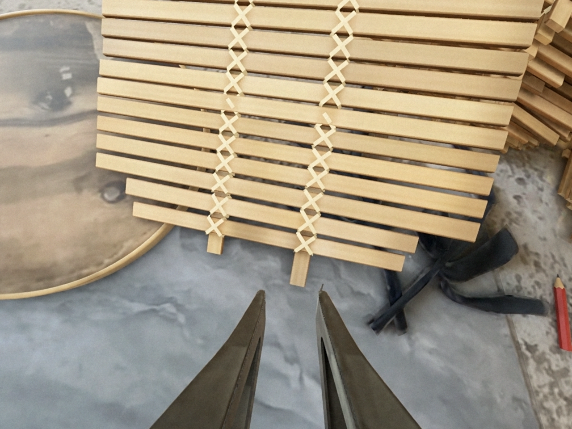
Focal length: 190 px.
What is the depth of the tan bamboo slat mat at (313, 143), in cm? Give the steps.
Actual span ≈ 32.9 cm
Endpoints: (96, 143), (504, 143)
Span in pixels = 504 − 96 = 408 px
Depth = focal length × actual span / span in pixels = 190 × 32.9 / 408 = 15.3 cm
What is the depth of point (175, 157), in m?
0.166
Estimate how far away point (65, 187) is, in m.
0.181
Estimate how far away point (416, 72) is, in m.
0.137
